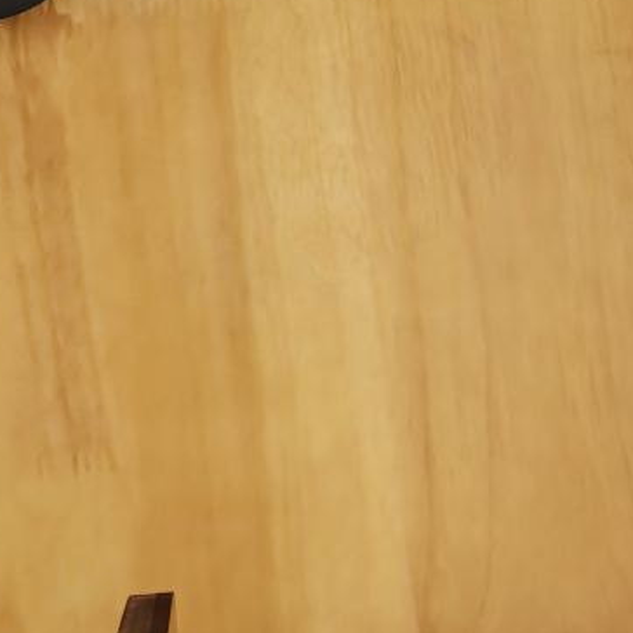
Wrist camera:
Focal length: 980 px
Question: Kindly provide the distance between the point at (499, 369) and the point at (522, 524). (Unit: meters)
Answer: 0.045

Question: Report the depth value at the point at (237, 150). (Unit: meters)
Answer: 0.285

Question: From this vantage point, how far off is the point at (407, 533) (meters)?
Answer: 0.280

